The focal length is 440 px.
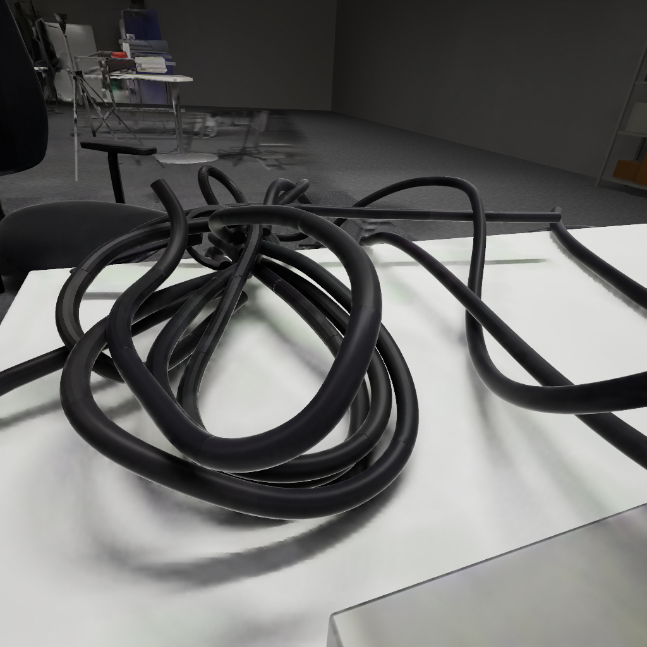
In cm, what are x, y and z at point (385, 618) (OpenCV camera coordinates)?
(0.9, 4.3, 6.3)

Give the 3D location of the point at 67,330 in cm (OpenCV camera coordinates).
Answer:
(-6.6, 0.2, 11.2)

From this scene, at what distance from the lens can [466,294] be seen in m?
0.149

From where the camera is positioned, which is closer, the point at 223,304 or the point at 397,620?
the point at 397,620

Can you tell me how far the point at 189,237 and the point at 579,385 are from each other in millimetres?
137

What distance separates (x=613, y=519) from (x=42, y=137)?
5.309ft

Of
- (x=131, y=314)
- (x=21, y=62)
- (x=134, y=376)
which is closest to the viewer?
(x=134, y=376)

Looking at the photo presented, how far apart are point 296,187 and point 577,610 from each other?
0.613ft

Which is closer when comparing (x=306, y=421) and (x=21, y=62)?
(x=306, y=421)

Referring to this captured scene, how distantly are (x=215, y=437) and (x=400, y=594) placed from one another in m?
0.037

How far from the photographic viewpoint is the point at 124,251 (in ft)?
0.452

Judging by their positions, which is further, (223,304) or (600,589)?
(223,304)

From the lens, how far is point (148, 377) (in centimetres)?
8.8

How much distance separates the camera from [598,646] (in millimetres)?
62

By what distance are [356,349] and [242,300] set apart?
10.5 centimetres

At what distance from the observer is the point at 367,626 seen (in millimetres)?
62

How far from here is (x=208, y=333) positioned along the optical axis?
0.417 ft

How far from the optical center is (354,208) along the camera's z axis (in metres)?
0.205

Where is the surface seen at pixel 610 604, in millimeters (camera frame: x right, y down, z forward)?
(44, 43, 67)

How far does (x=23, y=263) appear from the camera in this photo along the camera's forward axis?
0.977 metres

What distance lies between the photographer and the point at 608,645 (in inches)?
2.43

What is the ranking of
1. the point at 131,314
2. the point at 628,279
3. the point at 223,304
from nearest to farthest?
the point at 131,314
the point at 223,304
the point at 628,279
